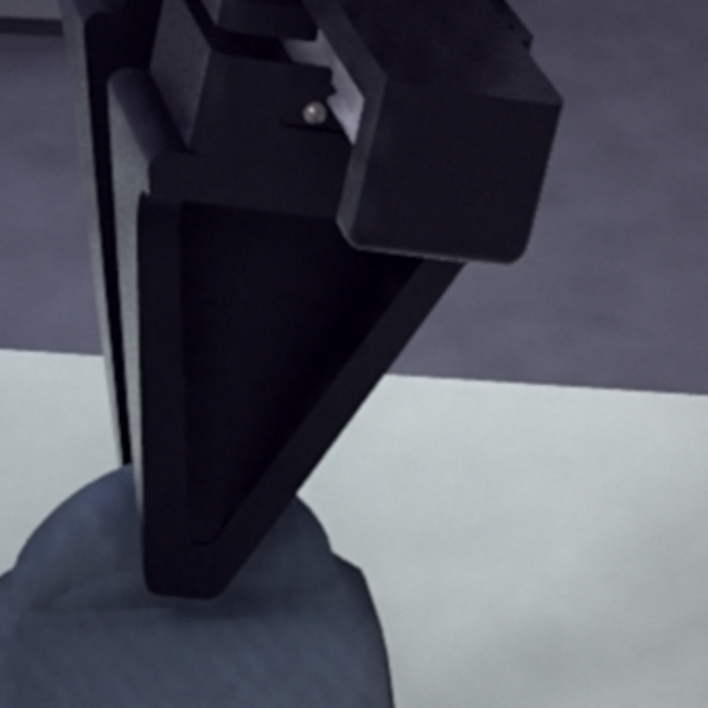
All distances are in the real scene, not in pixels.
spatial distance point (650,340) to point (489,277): 0.10 metres
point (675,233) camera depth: 2.12 metres
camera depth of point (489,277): 2.07 metres
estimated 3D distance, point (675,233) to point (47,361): 1.48 metres
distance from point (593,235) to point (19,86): 0.35 metres
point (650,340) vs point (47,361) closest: Point (47,361)
